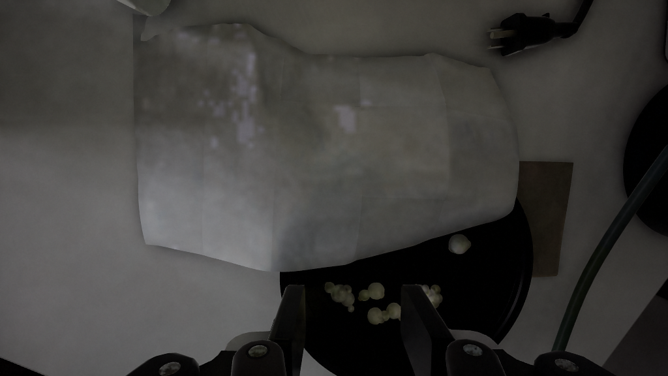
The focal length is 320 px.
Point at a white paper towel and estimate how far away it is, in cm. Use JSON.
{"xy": [469, 159], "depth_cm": 20.5}
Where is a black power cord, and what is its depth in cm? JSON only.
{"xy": [515, 30], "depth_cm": 23.8}
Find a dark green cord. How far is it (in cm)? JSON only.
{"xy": [583, 286], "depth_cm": 26.1}
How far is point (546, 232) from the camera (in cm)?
28.7
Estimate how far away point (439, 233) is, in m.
0.224
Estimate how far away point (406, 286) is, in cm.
11.7
